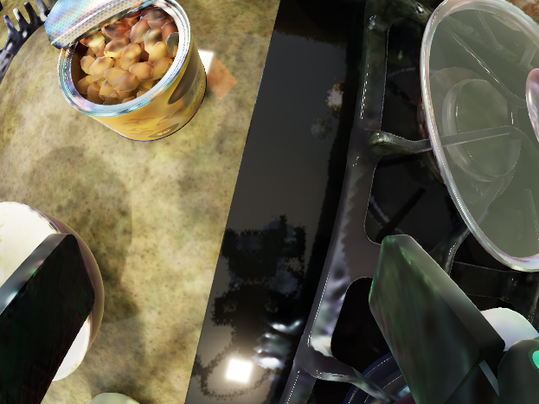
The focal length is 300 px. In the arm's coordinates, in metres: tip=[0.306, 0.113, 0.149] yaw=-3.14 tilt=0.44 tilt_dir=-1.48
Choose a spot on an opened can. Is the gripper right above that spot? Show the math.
Opened can: at (186, 78)
Going straight down, the gripper lands at: (243, 229)
Gap right in the picture ≈ -0.030 m
Gap up in the picture ≈ 0.085 m
Picture right, in the arm's axes = (cos(yaw), sin(yaw)) = (cos(-3.14), sin(-3.14)) = (-1.000, -0.002)
Picture up, in the arm's axes = (-sin(yaw), cos(yaw)) = (0.002, -1.000)
Move = gap right · picture right + gap up · picture up = -0.030 · (-1.000, -0.002) + 0.085 · (0.002, -1.000) = (0.030, -0.085) m
Target = tip + move = (0.306, 0.113) + (0.030, -0.085) = (0.336, 0.028) m
Length of the move = √(0.030² + (-0.085)²) = 0.090 m
Lined up (within 0.02 m)? 0.090 ≥ 0.02, so no
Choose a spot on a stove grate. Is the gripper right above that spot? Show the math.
Stove grate: at (314, 363)
Going straight down, the gripper lands at: (243, 229)
Gap right in the picture ≈ 0.041 m
Gap up in the picture ≈ -0.072 m
Picture right, in the arm's axes = (cos(yaw), sin(yaw)) = (cos(-3.14), sin(-3.14)) = (-1.000, -0.002)
Picture up, in the arm's axes = (-sin(yaw), cos(yaw)) = (0.002, -1.000)
Move = gap right · picture right + gap up · picture up = 0.041 · (-1.000, -0.002) + (-0.072) · (0.002, -1.000) = (-0.041, 0.072) m
Target = tip + move = (0.306, 0.113) + (-0.041, 0.072) = (0.265, 0.185) m
Length of the move = √((-0.041)² + 0.072²) = 0.083 m
Lined up (within 0.02 m)? 0.083 ≥ 0.02, so no
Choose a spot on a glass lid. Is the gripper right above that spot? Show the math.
Glass lid: at (490, 151)
Going straight down, the gripper lands at: (243, 229)
Gap right in the picture ≈ 0.129 m
Gap up in the picture ≈ 0.040 m
Picture right, in the arm's axes = (cos(yaw), sin(yaw)) = (cos(-3.14), sin(-3.14)) = (-1.000, -0.002)
Picture up, in the arm's axes = (-sin(yaw), cos(yaw)) = (0.002, -1.000)
Move = gap right · picture right + gap up · picture up = 0.129 · (-1.000, -0.002) + 0.040 · (0.002, -1.000) = (-0.129, -0.040) m
Target = tip + move = (0.306, 0.113) + (-0.129, -0.040) = (0.177, 0.073) m
Length of the move = √((-0.129)² + (-0.040)²) = 0.135 m
Lined up (within 0.02 m)? 0.135 ≥ 0.02, so no
